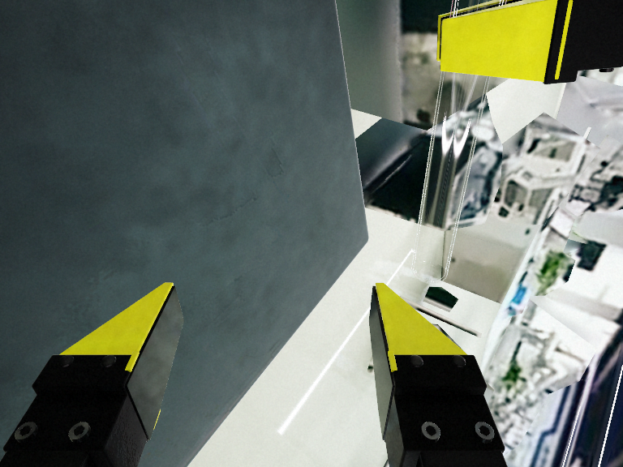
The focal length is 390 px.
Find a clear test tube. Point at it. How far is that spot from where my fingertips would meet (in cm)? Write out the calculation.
Where the fingertips would meet: pixel (275, 309), depth ≈ 14.0 cm
Clear test tube: pixel (461, 135), depth ≈ 17.6 cm
Forward = object depth - fingertip depth = 17.6 - 14.0 = 3.6 cm
Right of the fingertips ≈ 8.0 cm
Down from the fingertips ≈ -7.1 cm
Straight-line distance = √(forward² + right² + down²) = √(3.6² + 8.0² + (-7.1)²) = 11.3 cm
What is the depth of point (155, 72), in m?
0.271
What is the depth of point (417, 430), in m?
0.091
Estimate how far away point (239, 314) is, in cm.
42.9
